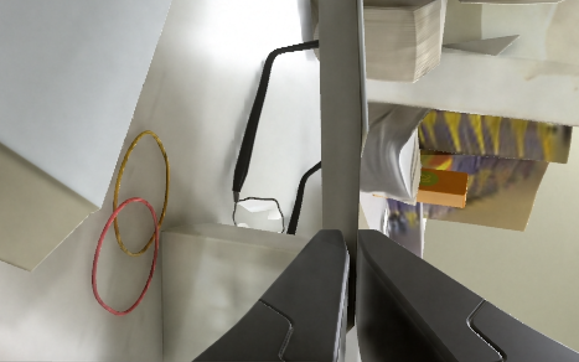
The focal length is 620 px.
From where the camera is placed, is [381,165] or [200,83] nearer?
[200,83]

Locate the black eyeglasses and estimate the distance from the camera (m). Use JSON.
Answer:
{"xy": [259, 212], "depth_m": 0.400}

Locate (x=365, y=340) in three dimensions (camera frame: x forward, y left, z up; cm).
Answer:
(9.7, -1.2, -2.5)

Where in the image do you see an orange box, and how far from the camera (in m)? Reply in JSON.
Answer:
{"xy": [437, 185], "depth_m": 0.873}

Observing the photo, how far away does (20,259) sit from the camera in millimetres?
159

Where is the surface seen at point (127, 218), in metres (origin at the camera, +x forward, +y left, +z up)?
(0.282, 0.074, -0.017)

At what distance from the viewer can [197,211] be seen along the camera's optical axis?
0.35 meters

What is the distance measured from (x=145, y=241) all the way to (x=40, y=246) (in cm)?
13.6

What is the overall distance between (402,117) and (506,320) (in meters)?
0.59

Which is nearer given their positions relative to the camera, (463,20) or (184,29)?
(184,29)

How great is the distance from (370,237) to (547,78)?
1.650ft

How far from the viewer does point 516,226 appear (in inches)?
46.64

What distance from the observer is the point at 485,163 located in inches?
38.10

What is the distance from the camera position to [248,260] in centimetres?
30.0

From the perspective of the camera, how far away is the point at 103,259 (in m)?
0.27

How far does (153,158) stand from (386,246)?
0.22 meters

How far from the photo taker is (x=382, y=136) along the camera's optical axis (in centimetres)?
68.7

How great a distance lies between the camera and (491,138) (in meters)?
0.85

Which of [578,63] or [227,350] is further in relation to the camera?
[578,63]
